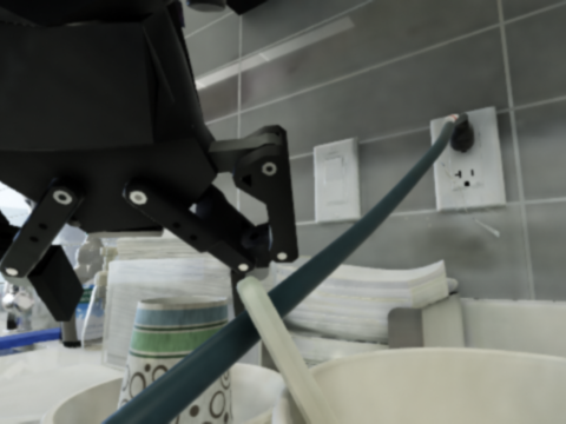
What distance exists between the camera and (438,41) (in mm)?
426

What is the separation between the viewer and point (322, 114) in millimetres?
514

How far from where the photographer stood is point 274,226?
151mm

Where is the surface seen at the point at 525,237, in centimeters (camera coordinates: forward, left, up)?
(34.7, -25.2, -2.6)

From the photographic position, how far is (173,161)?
0.438 ft

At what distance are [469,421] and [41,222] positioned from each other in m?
0.16

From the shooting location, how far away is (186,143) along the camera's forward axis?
12.9 centimetres

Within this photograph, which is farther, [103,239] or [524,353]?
[103,239]

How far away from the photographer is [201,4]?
0.547 ft

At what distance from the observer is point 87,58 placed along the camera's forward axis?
90 mm

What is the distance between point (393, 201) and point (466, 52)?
340 mm

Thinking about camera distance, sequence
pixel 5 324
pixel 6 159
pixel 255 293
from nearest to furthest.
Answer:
1. pixel 255 293
2. pixel 6 159
3. pixel 5 324

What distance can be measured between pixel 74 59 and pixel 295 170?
1.471 ft

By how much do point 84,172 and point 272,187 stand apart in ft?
0.23

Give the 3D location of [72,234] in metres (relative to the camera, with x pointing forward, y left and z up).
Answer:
(0.909, 0.525, -0.058)

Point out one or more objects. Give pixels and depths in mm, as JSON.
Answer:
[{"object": "plastic utensil", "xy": [257, 309], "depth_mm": 69}, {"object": "long blue bar", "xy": [38, 338], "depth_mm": 720}]

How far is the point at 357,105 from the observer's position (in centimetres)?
48.1

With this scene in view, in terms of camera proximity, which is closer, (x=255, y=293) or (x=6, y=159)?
(x=255, y=293)
